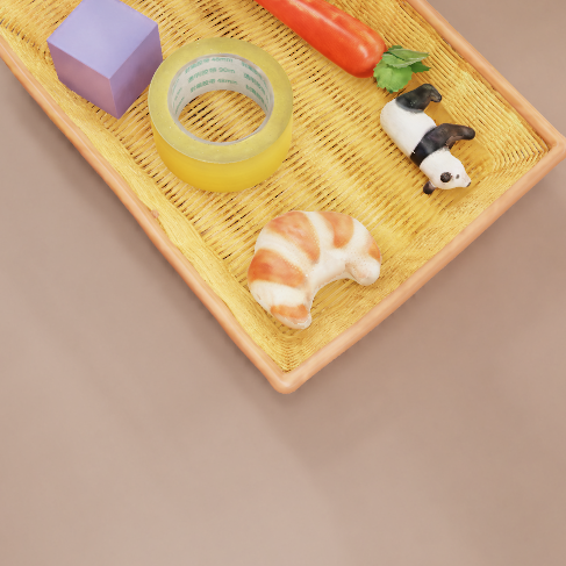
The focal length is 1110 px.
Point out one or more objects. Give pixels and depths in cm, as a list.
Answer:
- purple block (102, 47): 83.9 cm
- yellow tape roll (205, 173): 83.6 cm

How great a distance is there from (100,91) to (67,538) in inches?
13.23

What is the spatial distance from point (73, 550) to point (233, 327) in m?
0.190

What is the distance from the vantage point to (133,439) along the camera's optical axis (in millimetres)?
799

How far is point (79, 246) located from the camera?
854 millimetres

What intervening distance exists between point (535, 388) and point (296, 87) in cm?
30.6

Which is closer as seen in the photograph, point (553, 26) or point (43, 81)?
point (43, 81)

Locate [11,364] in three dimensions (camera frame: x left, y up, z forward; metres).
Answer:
(0.199, -0.060, 0.818)

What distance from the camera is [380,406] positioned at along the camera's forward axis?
81.0 cm

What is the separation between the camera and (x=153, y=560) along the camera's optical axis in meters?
0.767

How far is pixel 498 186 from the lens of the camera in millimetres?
836

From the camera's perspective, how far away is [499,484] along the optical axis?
790 mm

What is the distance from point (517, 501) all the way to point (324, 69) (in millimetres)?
375

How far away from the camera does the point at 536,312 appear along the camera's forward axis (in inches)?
33.06

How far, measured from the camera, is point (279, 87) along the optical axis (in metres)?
0.844

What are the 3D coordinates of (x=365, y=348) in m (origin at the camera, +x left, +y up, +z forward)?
(-0.062, -0.048, 0.827)
